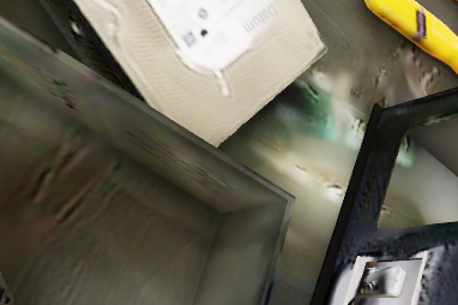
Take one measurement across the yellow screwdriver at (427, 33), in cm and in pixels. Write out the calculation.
Real span ≈ 1.8 cm
Edge pixels: (418, 45), (438, 19)
Span in the image = √((438 - 418)² + (45 - 19)²) = 33 px
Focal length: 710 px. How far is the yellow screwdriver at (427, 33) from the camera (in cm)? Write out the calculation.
Distance from the camera = focal length × real span / span in the image = 710 × 1.8 / 33 = 38.7 cm
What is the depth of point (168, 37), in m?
0.275
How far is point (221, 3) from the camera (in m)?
0.293
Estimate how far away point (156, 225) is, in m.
0.281
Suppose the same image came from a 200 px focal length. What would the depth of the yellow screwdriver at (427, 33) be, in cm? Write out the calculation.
Distance from the camera = focal length × real span / span in the image = 200 × 1.8 / 33 = 10.9 cm
